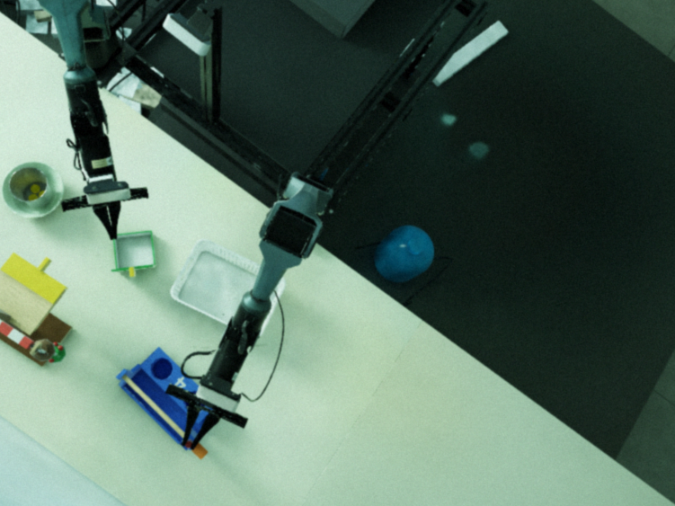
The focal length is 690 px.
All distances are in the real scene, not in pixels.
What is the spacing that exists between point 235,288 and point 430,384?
507 mm

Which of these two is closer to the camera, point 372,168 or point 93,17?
point 93,17

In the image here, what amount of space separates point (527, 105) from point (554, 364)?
3.230 feet

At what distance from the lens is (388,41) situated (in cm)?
176.2

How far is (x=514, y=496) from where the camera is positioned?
1.583m

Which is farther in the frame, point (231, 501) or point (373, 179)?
point (373, 179)

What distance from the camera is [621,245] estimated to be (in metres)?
2.594

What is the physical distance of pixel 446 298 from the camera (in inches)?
95.80

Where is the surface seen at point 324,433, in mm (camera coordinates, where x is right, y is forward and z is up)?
(-30, 1536, -405)

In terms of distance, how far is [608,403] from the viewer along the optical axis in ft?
8.079

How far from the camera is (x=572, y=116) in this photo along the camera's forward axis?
2664 millimetres

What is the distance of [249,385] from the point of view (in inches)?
60.16

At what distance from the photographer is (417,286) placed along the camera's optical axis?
7.952 ft

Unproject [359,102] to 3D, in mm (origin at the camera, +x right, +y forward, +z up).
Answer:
(54, 1715, 378)

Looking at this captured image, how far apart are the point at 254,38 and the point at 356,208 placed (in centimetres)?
87.3

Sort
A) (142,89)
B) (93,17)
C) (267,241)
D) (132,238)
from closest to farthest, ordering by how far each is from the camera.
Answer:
(267,241) < (93,17) < (132,238) < (142,89)

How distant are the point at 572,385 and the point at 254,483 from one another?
1.405m

